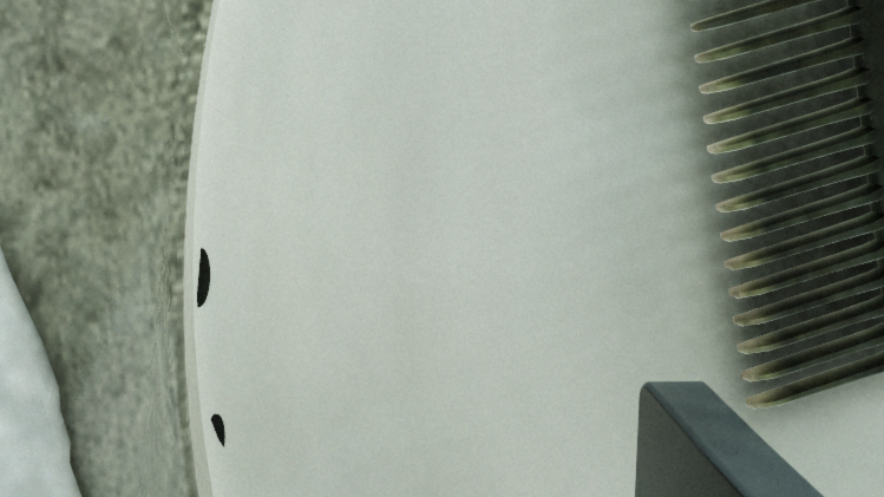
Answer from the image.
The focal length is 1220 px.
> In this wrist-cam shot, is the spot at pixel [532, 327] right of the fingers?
yes
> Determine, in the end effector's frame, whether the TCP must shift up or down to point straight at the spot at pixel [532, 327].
down
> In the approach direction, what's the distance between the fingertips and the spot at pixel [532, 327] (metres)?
~0.162 m
